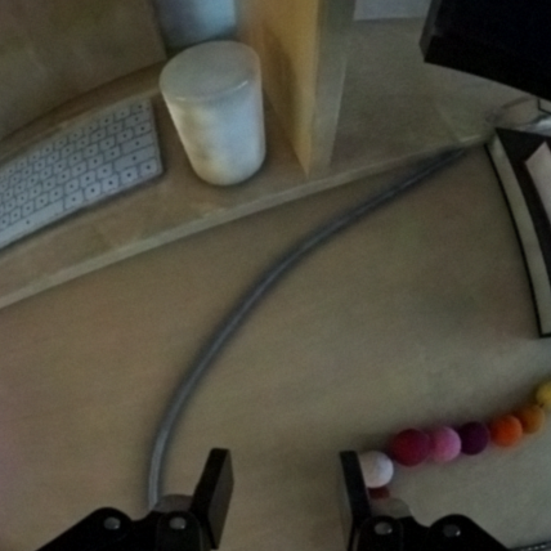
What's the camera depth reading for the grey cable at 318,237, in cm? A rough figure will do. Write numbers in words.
twenty-five centimetres
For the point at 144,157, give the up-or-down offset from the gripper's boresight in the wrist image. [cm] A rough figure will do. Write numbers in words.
sixteen centimetres up
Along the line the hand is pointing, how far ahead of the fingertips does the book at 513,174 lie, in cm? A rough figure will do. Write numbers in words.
sixteen centimetres
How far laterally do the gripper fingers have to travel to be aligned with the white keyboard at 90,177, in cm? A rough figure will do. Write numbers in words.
eighteen centimetres to the left
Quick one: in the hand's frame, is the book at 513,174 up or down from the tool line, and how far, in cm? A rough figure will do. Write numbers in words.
fifteen centimetres up
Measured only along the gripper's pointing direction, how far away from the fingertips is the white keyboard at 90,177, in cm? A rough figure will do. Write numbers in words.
fourteen centimetres
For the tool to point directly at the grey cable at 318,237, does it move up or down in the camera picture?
up
